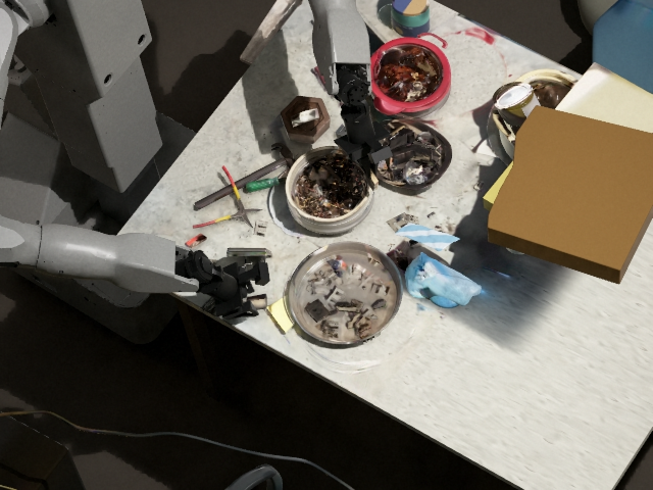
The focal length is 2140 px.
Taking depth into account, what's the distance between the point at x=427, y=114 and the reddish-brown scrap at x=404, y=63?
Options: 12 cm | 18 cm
12 cm
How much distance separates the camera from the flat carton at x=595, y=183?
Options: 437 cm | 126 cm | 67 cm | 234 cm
437 cm
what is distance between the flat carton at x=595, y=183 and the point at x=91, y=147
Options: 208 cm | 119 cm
119 cm
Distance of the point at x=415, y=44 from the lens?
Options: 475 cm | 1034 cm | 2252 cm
475 cm
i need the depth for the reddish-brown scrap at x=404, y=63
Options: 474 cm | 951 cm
474 cm
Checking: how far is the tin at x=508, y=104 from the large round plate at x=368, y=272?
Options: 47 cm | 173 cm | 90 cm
47 cm
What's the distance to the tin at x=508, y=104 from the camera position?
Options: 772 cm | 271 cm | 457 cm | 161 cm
457 cm
